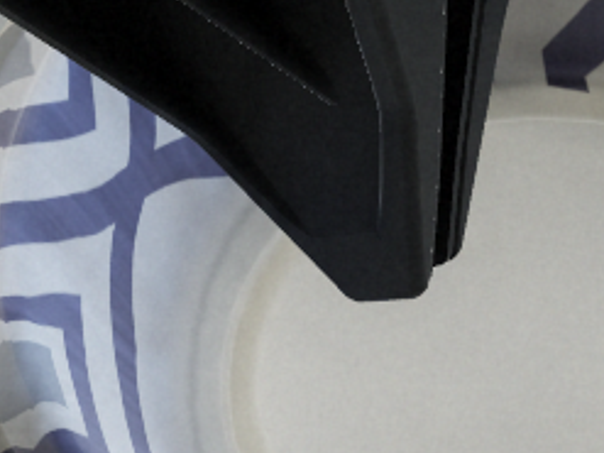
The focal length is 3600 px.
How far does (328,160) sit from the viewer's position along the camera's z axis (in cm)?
37.7

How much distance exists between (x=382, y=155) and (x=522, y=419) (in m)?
0.09

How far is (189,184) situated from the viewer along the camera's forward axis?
1.504 ft

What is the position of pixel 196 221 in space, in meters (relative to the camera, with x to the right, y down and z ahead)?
(-0.013, -0.001, 0.460)

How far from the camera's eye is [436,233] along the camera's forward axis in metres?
0.39

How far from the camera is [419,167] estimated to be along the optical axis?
1.207 feet

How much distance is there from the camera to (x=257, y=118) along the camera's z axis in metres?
0.38

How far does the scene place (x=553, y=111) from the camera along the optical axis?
18.74 inches

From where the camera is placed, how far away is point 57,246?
431 millimetres

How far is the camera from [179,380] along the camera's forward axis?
0.45 metres

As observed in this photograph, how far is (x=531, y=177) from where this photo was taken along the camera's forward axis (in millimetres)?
468

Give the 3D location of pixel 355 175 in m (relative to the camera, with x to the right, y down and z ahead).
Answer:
(0.006, -0.005, 0.376)

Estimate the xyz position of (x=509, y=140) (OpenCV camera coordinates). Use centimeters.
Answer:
(2.7, -1.1, 47.2)
